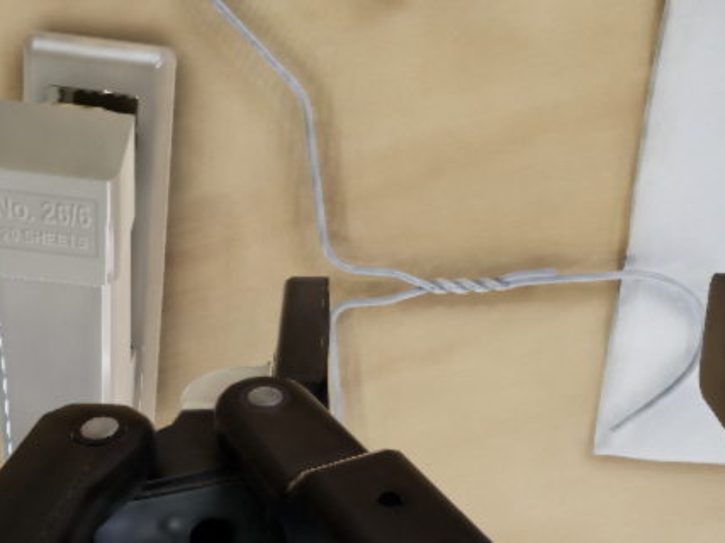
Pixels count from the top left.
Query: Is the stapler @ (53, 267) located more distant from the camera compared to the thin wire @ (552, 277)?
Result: no
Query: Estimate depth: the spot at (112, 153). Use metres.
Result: 0.226 metres
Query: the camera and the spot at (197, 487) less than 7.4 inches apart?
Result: yes
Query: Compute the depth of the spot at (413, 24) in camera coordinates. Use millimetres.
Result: 271 millimetres
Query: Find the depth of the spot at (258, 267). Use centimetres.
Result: 29.6 centimetres
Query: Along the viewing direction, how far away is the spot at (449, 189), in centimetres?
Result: 28.9 centimetres
